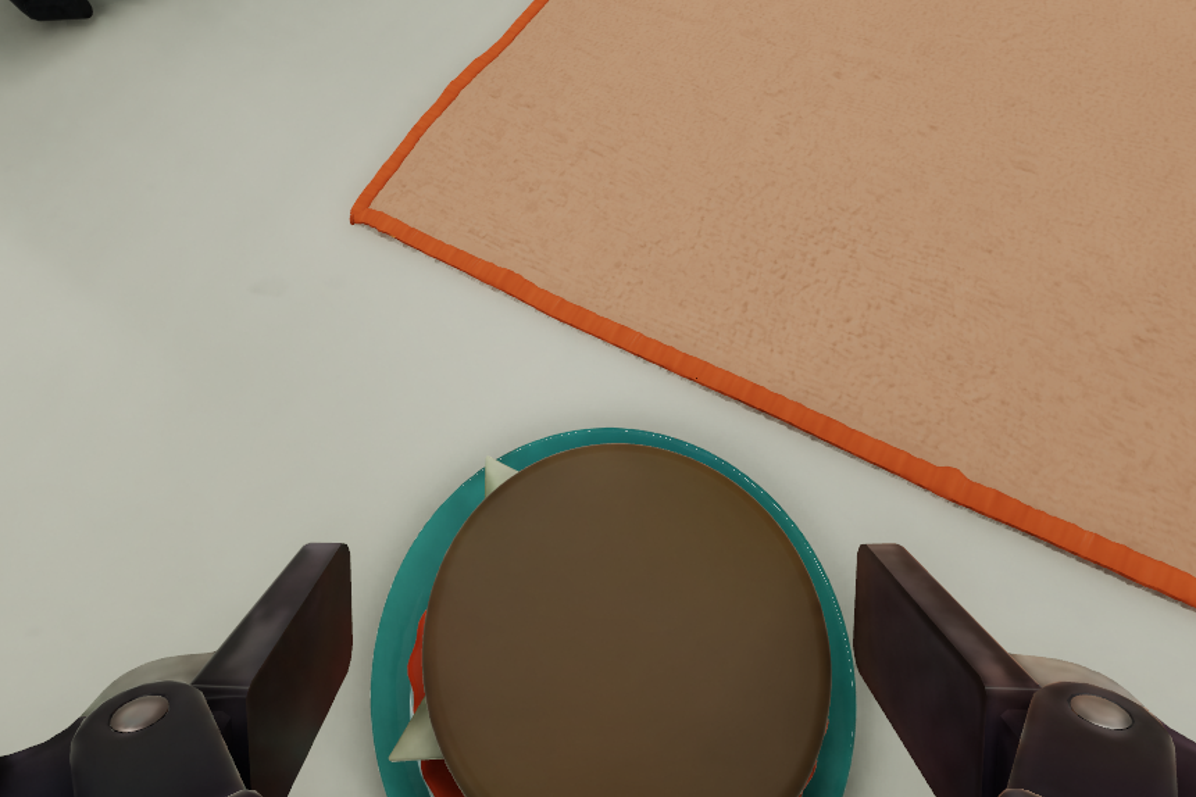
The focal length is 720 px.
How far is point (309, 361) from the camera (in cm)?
21.0
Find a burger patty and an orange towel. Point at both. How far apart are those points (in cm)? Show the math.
Burger patty: at (702, 661), depth ≈ 11.6 cm
Orange towel: at (943, 286), depth ≈ 19.6 cm
Difference across the image ≈ 10.1 cm
Depth difference = 19.6 - 11.6 = 8.0 cm
Distance = sqrt(difference across the image^2 + depth difference^2) = sqrt(10.1^2 + 8.0^2) = 12.9 cm
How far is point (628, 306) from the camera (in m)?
0.20
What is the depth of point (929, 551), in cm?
16.2
